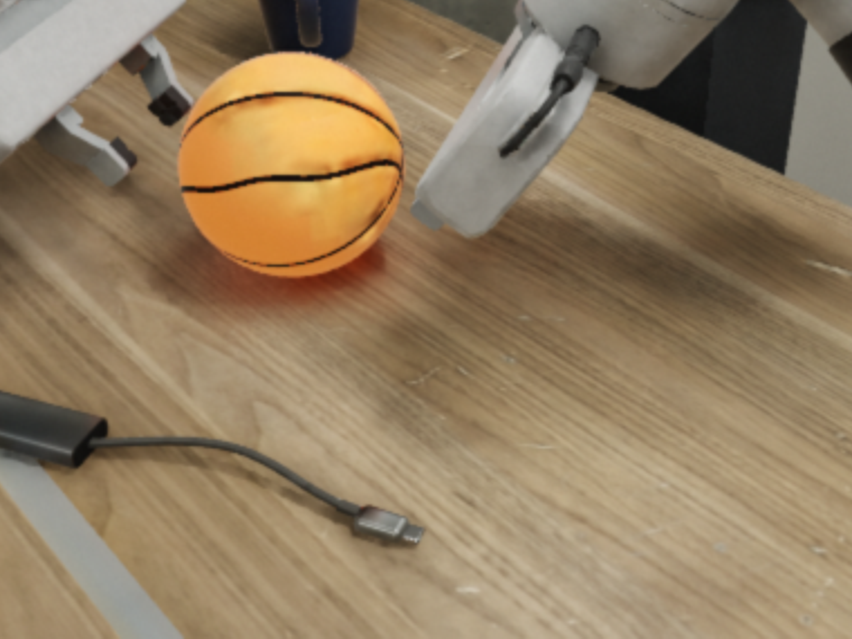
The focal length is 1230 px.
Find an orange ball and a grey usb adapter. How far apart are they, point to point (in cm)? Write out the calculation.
Orange ball: pixel (294, 164), depth: about 59.9 cm
Grey usb adapter: pixel (45, 431), depth: about 54.9 cm
Gap across the image: about 16.0 cm
Depth gap = 59.9 - 54.9 = 5.0 cm
Straight-line distance = sqrt(gap across the image^2 + depth gap^2) = sqrt(16.0^2 + 5.0^2) = 16.8 cm
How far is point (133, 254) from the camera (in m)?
0.69
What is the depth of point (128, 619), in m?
0.47
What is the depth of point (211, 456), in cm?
55.2
